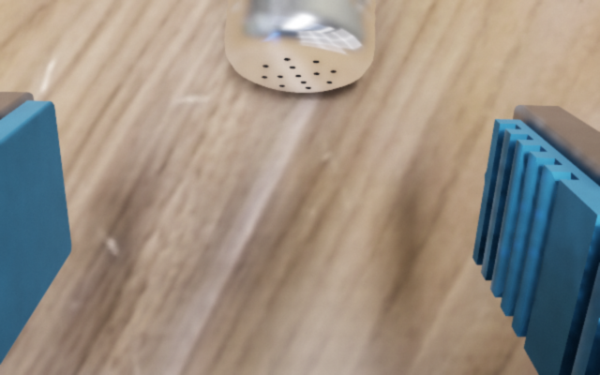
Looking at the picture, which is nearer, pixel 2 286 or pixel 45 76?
pixel 2 286

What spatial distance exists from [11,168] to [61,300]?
0.085 meters

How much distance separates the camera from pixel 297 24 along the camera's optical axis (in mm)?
125

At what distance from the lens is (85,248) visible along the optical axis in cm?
14.6

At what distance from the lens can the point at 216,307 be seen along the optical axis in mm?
144

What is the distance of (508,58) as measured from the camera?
6.44 inches

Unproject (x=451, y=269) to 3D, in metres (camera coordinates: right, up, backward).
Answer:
(0.036, -0.019, -0.148)

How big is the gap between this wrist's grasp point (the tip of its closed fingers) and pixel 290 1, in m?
0.055

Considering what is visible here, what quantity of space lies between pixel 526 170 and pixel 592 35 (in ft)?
0.384

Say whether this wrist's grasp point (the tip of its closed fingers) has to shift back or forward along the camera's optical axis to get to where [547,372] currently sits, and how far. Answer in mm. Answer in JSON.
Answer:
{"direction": "back", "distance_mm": 21}

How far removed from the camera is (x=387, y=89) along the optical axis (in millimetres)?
160

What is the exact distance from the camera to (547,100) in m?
0.161

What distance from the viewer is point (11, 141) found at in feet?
0.216

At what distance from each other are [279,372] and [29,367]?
0.055 meters

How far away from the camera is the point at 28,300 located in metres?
0.071

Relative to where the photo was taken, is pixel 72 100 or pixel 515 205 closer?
pixel 515 205

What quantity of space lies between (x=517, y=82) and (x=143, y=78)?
0.312 feet

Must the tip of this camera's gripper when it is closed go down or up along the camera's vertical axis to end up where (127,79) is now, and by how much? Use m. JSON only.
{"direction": "up", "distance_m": 0.027}

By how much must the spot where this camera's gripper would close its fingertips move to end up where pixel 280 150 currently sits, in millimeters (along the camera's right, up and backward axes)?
(-2, 9, -71)

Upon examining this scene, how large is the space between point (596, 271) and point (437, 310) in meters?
0.092

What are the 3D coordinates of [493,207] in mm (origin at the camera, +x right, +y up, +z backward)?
(24, -3, -79)

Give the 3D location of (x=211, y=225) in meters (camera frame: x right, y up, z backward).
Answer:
(-0.021, -0.009, -0.149)

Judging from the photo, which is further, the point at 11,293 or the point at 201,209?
the point at 201,209

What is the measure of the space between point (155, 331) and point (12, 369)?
1.25 inches

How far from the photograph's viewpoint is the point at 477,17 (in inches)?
6.55
